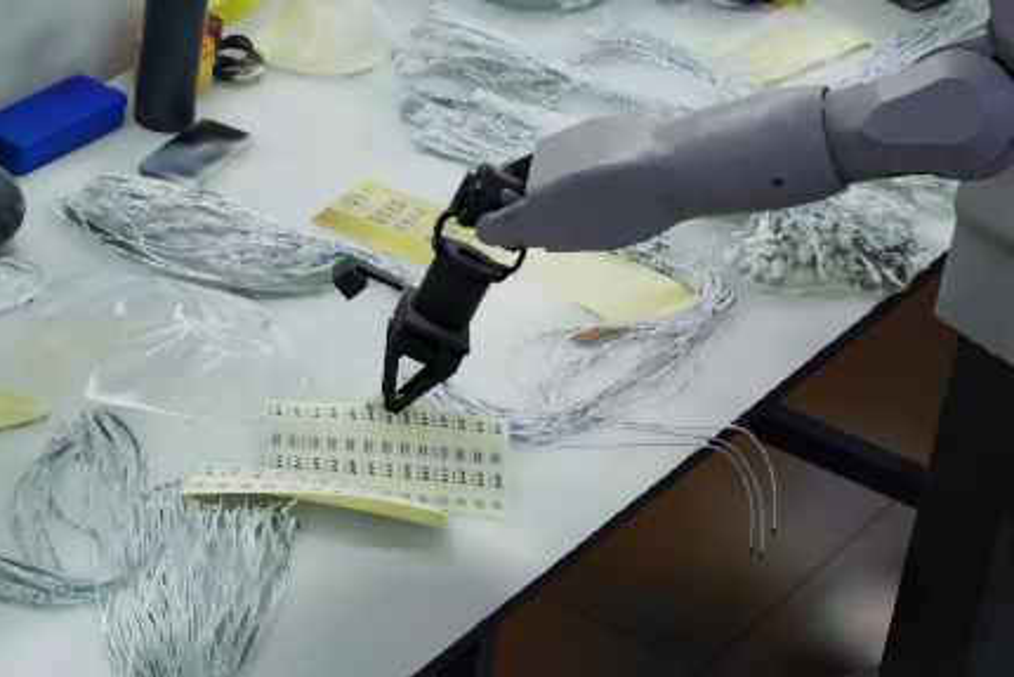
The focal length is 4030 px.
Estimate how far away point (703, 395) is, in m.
3.902
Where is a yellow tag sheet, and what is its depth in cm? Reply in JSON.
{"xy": [390, 222], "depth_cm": 411.0}
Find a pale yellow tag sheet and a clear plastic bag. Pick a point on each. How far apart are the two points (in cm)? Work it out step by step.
Pale yellow tag sheet: pixel (437, 475), depth ≈ 368.4 cm
Clear plastic bag: pixel (225, 357), depth ≈ 377.4 cm
Gap in the image plane ≈ 22.7 cm
Depth gap = 377.4 - 368.4 = 9.0 cm
Straight-line distance = sqrt(gap in the image plane^2 + depth gap^2) = sqrt(22.7^2 + 9.0^2) = 24.4 cm
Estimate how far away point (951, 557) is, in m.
4.077
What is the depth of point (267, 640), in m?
3.444
